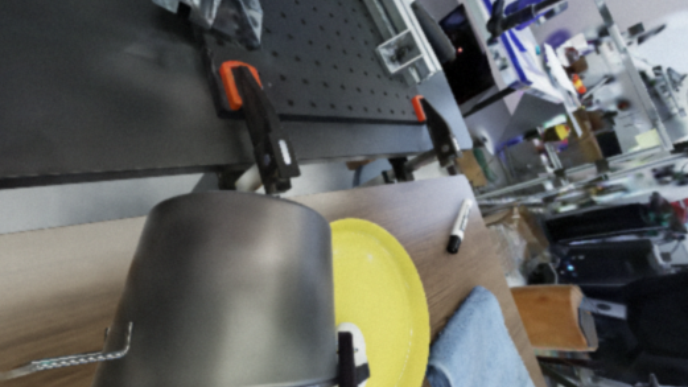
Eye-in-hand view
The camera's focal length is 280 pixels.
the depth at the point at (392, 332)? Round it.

29 centimeters

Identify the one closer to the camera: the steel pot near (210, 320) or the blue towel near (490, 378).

The steel pot

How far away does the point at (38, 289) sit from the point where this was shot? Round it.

15 centimeters

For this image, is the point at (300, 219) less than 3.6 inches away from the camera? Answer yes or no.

No

